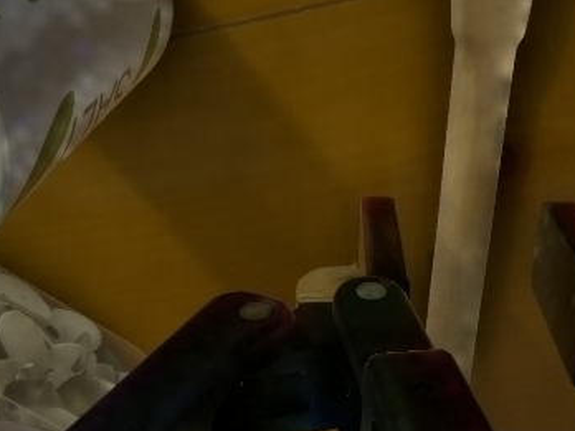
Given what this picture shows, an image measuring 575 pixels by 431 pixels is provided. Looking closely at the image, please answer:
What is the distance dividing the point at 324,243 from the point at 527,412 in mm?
73

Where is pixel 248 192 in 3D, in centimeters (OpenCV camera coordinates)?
(-0.9, -0.5, 19.3)

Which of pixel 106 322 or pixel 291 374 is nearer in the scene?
pixel 291 374

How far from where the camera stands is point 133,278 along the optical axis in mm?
205

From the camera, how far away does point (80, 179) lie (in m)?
0.20

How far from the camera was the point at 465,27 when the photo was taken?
6.27 inches

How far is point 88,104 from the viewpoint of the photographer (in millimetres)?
124

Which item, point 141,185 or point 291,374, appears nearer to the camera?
point 291,374

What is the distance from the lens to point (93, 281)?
0.678ft

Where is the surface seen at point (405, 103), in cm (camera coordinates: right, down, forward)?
(2.6, -2.5, 18.1)

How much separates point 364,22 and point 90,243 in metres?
0.09

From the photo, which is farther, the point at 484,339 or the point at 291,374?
the point at 484,339

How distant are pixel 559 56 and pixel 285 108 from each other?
0.06m

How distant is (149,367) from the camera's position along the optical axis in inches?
4.28

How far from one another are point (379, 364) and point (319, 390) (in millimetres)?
25

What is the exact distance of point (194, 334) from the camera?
0.380ft

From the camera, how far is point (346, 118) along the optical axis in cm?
18.4

